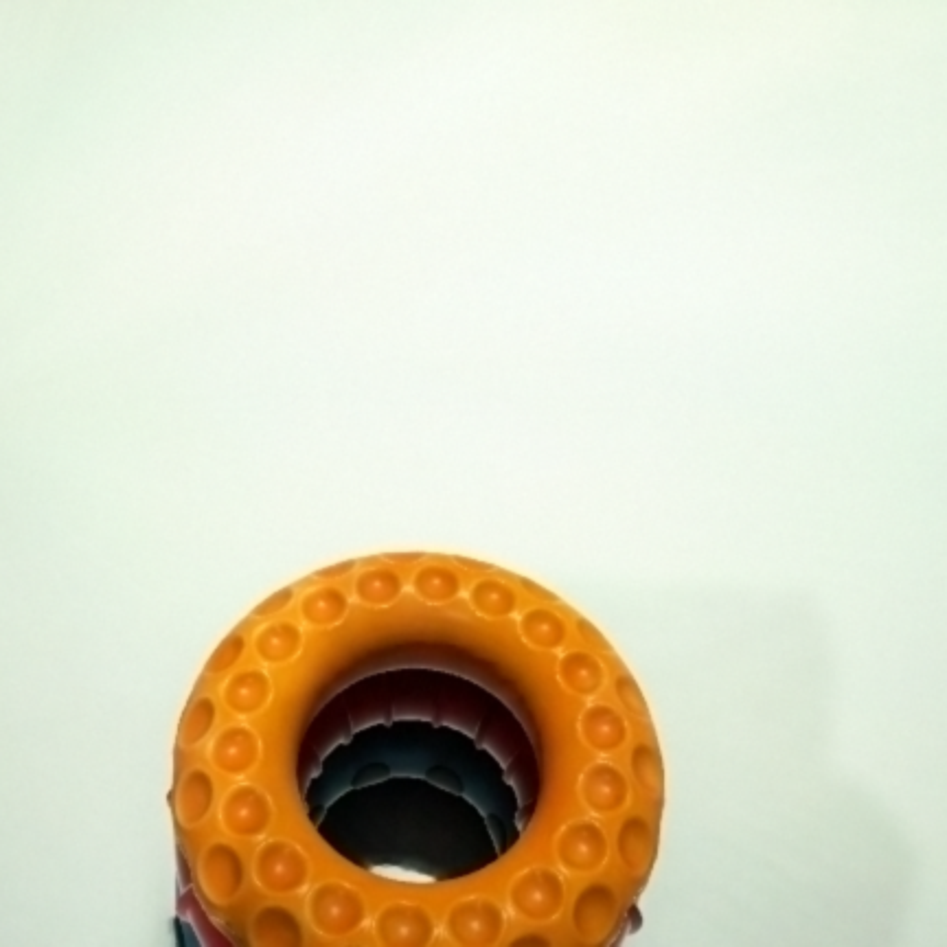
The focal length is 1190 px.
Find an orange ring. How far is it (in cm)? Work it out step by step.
Position in the image: (404, 619)
Edge pixels: (173, 748), (659, 748)
Apparent size = 659 - 173 = 486 px
Physical size ≈ 8.6 cm
Depth = focal length × physical size / apparent size = 1190 × 8.6 / 486 = 21.1 cm
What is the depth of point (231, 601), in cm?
31.4
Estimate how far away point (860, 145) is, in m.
0.45
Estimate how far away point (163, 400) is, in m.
0.35
